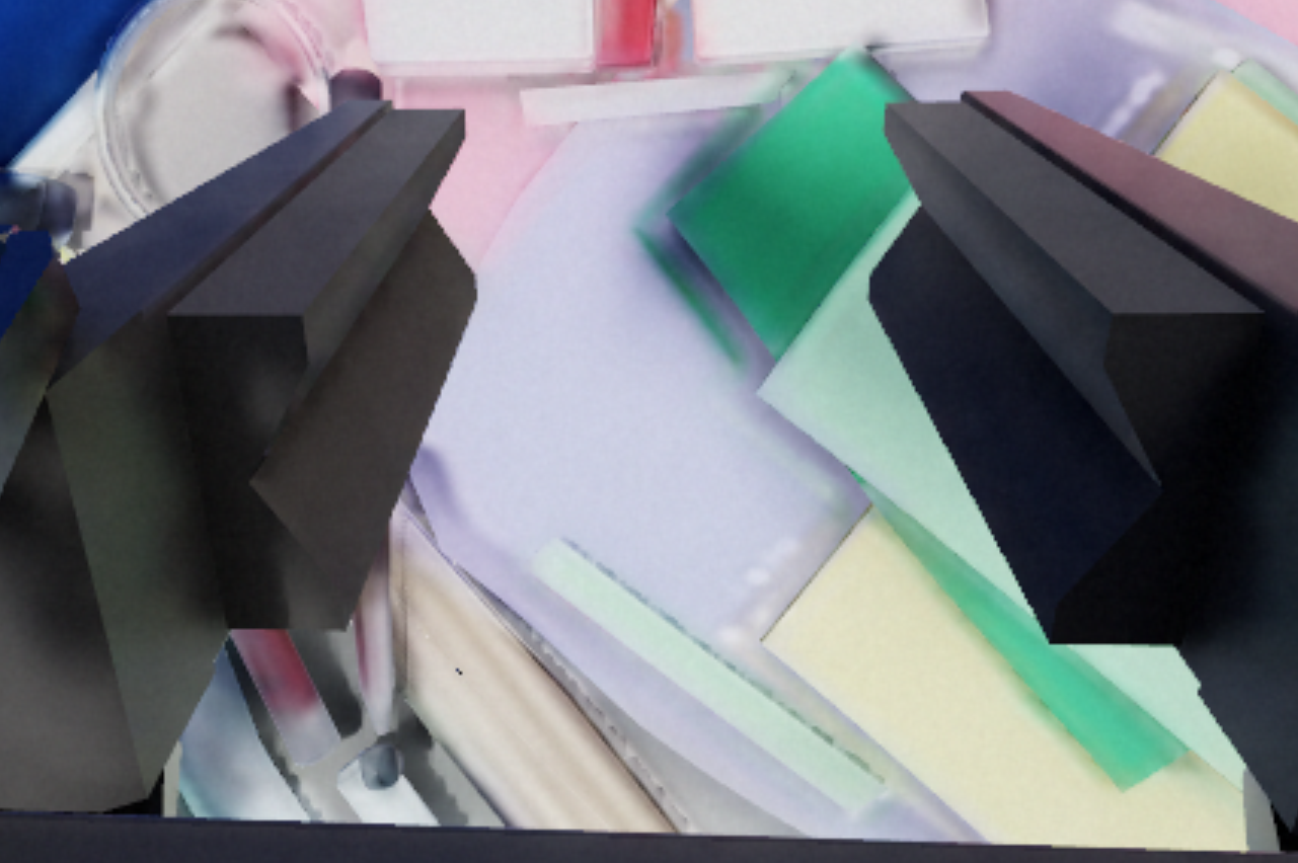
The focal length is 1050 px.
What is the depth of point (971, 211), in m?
0.077
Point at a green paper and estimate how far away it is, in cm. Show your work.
Location: (791, 183)
Edge pixels: (751, 135), (863, 247)
Apparent size = √((863 − 751)² + (247 − 135)²) = 158 px
True size ≈ 3.1 cm
Distance = focal length × true size / apparent size = 1050 × 3.1 / 158 = 20.6 cm
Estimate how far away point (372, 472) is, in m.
0.074
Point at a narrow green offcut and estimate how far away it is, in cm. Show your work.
Location: (618, 609)
Edge pixels: (538, 551), (869, 801)
Apparent size = √((869 − 538)² + (801 − 551)²) = 415 px
True size ≈ 8.1 cm
Distance = focal length × true size / apparent size = 1050 × 8.1 / 415 = 20.5 cm
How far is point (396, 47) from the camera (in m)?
0.218
